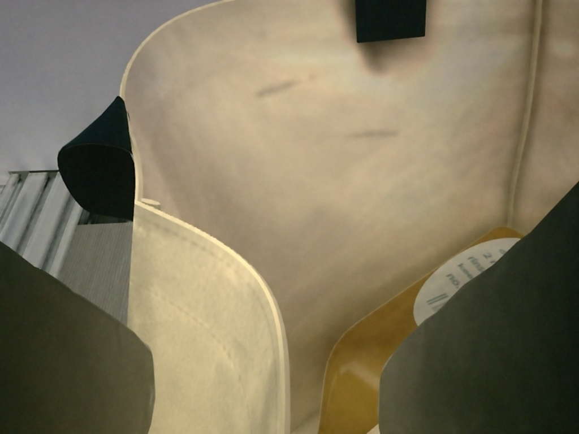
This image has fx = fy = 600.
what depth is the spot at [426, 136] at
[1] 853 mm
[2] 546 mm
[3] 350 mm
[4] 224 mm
[3]
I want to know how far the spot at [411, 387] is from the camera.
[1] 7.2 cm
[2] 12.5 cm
[1]
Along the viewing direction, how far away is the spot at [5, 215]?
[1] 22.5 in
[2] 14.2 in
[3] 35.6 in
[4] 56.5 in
[1]
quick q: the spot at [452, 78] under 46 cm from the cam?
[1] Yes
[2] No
[1]
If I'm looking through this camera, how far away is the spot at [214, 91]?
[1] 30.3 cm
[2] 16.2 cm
[1]
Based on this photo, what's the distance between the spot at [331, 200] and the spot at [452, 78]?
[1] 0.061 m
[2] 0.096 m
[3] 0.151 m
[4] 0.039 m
[2]
